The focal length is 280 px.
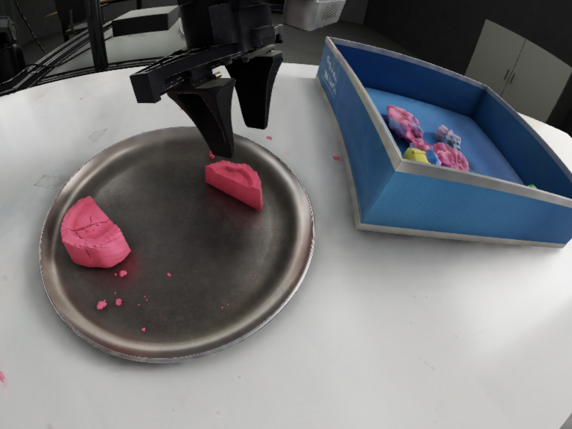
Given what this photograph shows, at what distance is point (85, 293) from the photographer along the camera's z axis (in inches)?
6.86

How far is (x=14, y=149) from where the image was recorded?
27.0 cm

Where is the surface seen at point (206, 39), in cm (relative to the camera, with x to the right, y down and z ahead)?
(-5.3, -11.8, 15.4)

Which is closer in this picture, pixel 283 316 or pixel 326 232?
pixel 283 316

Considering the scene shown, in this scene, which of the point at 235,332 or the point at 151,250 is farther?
the point at 151,250

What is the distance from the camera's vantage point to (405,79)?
0.485 metres

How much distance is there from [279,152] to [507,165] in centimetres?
45.3

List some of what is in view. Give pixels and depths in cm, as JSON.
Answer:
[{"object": "pink dough", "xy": [227, 179], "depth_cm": 25.0}, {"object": "blue box", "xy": [417, 199], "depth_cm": 22.1}]

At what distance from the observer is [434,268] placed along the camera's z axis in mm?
241

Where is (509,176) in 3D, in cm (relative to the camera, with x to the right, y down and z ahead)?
(41.2, -6.4, 38.5)

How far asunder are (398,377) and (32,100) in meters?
0.745

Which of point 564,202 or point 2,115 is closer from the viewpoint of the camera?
point 564,202

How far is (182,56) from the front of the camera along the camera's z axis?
14.8 cm

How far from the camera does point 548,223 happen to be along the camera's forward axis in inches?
9.61

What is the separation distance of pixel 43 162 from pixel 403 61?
637mm

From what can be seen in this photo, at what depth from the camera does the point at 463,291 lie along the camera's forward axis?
227 millimetres

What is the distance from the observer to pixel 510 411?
144 millimetres

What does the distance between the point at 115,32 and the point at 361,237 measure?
1112 mm
